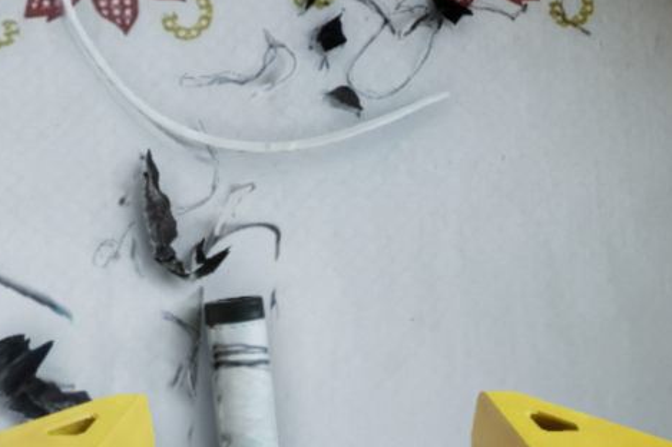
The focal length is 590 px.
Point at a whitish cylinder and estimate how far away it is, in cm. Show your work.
Pixel: (234, 396)
Opposite edges: (215, 405), (273, 399)
Apparent span = √((273 - 215)² + (405 - 399)²) = 58 px
Actual span ≈ 1.7 cm
Distance from the camera = focal length · actual span / apparent span = 590 · 1.7 / 58 = 17.3 cm
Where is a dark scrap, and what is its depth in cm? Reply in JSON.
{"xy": [158, 222], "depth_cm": 18.7}
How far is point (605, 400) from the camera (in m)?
0.20
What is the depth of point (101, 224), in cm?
19.2
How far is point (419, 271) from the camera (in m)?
0.20
